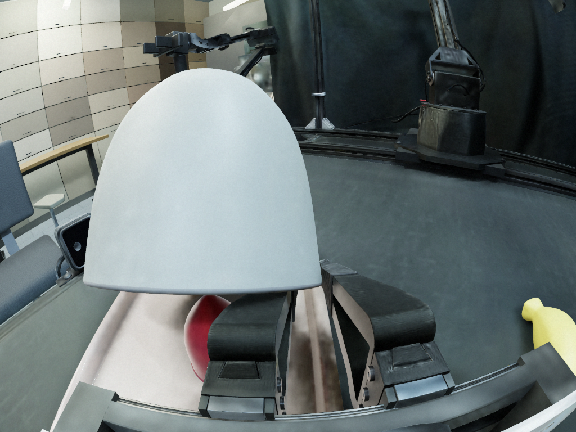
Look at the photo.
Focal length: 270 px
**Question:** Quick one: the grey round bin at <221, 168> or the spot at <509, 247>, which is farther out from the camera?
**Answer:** spot at <509, 247>

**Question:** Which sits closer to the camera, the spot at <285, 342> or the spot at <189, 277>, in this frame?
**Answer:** spot at <189, 277>

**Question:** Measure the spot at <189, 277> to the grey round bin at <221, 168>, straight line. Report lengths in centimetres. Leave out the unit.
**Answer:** 3.9

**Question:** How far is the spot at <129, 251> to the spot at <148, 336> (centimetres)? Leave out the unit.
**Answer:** 10.4

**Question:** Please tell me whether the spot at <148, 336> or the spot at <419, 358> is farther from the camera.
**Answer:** spot at <148, 336>

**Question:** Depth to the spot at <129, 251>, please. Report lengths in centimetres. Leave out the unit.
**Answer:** 7.9

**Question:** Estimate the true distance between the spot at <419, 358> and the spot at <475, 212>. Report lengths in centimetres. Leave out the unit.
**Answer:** 28.2

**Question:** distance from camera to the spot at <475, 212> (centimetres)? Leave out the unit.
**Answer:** 26.8

